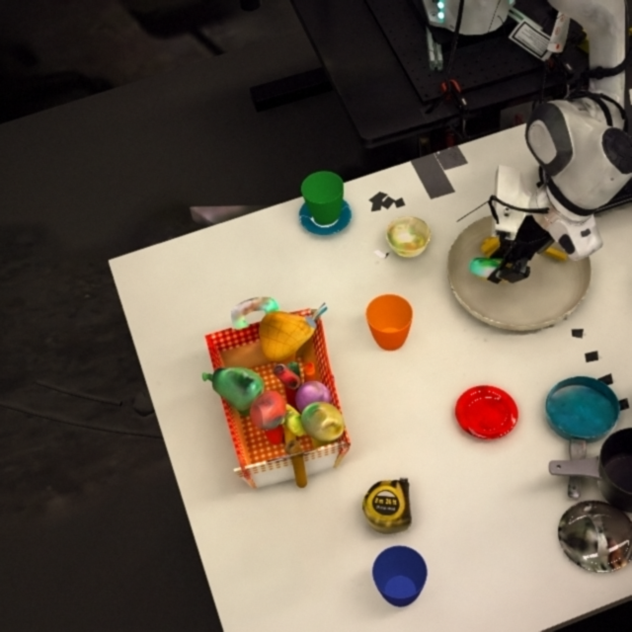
In the comparison between the small bowl at <400, 239> and the yellow-orange toy fruit at <285, 325>, the closer to the camera is the yellow-orange toy fruit.
Between the green toy pear at <231, 389> and point <29, 478>, the greater distance from the camera belongs to point <29, 478>.
In terms of distance to the camera, between the silver pot lid at <590, 536> and point <146, 432> the larger belongs to point <146, 432>.
The toy corn at <478, 269> has a depth from the camera of 5.8 feet.
Of the tape measure at <390, 515> and the green cup at <319, 190>, the one nearer the lens is the tape measure.
